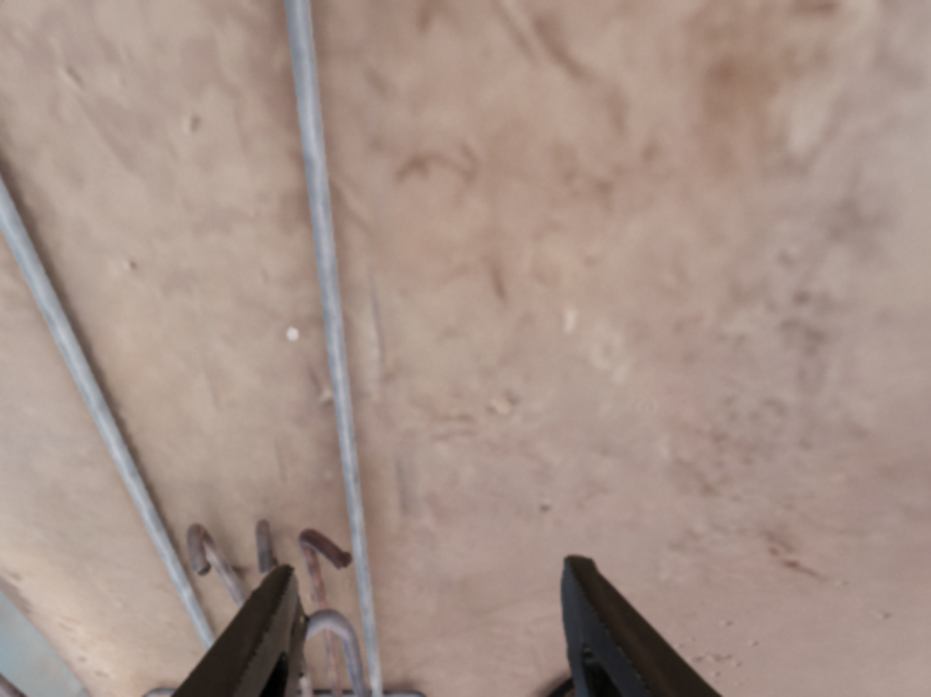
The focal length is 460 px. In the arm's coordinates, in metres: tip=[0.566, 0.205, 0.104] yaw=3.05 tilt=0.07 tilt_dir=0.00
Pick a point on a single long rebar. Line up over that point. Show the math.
Single long rebar: pixel (322, 217)
Spot straight below the gripper: (435, 289)
Error right in the picture ≈ -0.044 m
Error up in the picture ≈ 0.047 m
Picture right, in the arm's axes = (cos(yaw), sin(yaw)) = (cos(3.05), sin(3.05)) = (-0.996, 0.091)
Picture up, in the arm's axes = (-sin(yaw), cos(yaw)) = (-0.091, -0.996)
Move = error right × picture right + error up × picture up = -0.044 × (-0.996, 0.091) + 0.047 × (-0.091, -0.996) = (0.040, -0.051) m
Goal = tip + move = (0.566, 0.205) + (0.040, -0.051) = (0.606, 0.154) m
Length of the move = √(0.040² + (-0.051)²) = 0.065 m
Lined up before moving (within 0.02 m)? 0.065 ≥ 0.02, so no
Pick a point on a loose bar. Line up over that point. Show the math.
Loose bar: pixel (210, 549)
Spot straight below the gripper: (435, 289)
Error right in the picture ≈ -0.141 m
Error up in the picture ≈ -0.155 m
Picture right, in the arm's axes = (cos(yaw), sin(yaw)) = (cos(3.05), sin(3.05)) = (-0.996, 0.091)
Picture up, in the arm's axes = (-sin(yaw), cos(yaw)) = (-0.091, -0.996)
Move = error right × picture right + error up × picture up = -0.141 × (-0.996, 0.091) + (-0.155) × (-0.091, -0.996) = (0.155, 0.142) m
Goal = tip + move = (0.566, 0.205) + (0.155, 0.142) = (0.721, 0.347) m
Length of the move = √(0.155² + 0.142²) = 0.210 m
Lined up before moving (within 0.02 m)? 0.210 ≥ 0.02, so no
